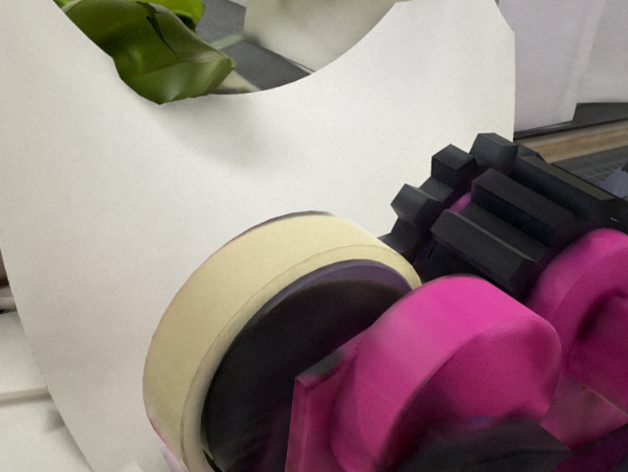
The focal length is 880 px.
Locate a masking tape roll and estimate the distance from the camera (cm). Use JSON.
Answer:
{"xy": [254, 276], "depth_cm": 23.2}

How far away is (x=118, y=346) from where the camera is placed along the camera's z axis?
0.345 meters

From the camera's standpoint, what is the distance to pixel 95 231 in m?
0.378

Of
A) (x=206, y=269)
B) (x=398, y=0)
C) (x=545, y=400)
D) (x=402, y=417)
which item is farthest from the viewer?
(x=398, y=0)

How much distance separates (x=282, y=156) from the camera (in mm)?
564

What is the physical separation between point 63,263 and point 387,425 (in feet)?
0.584

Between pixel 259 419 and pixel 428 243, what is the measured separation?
9.6 cm

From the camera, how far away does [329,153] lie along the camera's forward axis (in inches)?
22.70

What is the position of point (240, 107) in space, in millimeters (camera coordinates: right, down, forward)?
(-52, -90, 617)

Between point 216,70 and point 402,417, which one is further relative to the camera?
point 216,70

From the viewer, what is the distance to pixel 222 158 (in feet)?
1.736

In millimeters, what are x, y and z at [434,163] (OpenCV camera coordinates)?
(43, -26, 312)

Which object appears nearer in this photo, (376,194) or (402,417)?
(402,417)

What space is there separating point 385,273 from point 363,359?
0.032m

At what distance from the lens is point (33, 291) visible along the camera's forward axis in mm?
328

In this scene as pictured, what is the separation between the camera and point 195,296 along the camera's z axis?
237 millimetres

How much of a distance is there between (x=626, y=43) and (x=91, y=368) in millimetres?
593

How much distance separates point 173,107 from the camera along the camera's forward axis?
551mm
